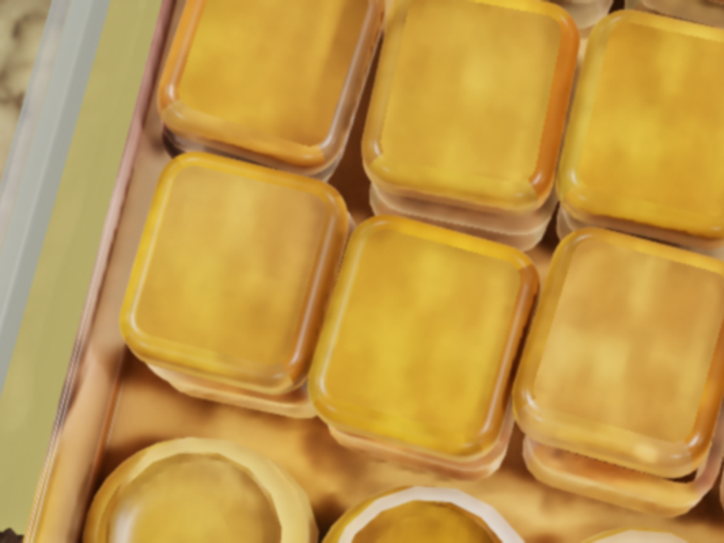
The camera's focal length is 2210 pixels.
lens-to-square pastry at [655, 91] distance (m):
0.550
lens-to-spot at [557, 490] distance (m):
0.590
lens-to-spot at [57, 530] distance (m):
0.569
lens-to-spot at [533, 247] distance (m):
0.604
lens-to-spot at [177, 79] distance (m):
0.553
